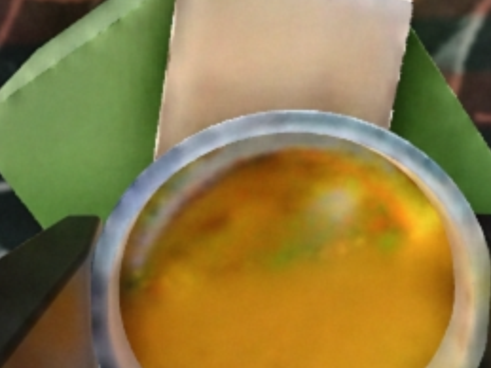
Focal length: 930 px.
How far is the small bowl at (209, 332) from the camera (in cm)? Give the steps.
Real span ≈ 4.1 cm
Edges: (91, 296), (490, 296)
Span in the image = 490 − 91 = 399 px
Depth = focal length × real span / span in the image = 930 × 4.1 / 399 = 9.6 cm
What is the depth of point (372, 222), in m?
0.10
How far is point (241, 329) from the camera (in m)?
0.10
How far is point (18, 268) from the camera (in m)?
0.09
